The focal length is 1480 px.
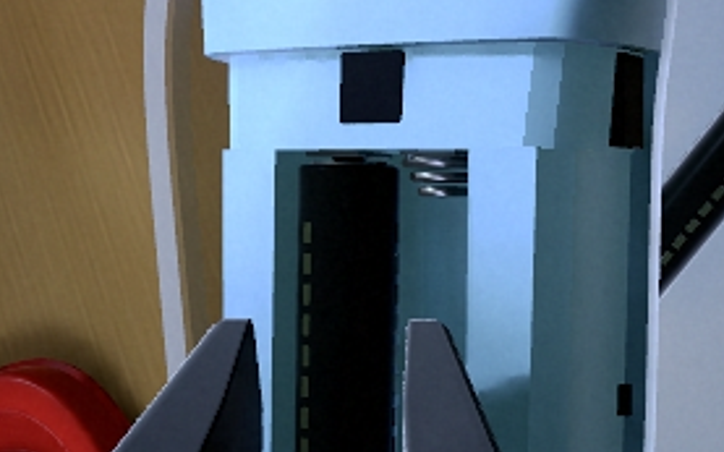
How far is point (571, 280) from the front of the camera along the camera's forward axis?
13.5cm

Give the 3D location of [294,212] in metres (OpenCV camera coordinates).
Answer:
(-0.007, -0.001, 0.150)

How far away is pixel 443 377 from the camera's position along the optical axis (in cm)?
11.7

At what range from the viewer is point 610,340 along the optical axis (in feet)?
0.46

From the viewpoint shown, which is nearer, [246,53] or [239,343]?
[239,343]

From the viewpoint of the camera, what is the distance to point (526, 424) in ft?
0.44

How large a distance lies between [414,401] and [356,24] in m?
0.04

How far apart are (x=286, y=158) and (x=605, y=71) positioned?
1.31 inches

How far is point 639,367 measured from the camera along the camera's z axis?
0.14 metres

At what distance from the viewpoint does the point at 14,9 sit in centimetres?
28.3

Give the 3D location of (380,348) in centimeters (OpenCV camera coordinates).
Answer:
(0.2, 1.2, 14.5)

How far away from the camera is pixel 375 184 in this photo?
0.14 meters

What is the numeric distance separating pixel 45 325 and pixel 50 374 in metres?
0.01

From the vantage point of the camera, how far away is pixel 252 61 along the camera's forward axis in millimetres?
150

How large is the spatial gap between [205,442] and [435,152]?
43mm

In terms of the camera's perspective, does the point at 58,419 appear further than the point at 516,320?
Yes

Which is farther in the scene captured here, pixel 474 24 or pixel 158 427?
pixel 474 24
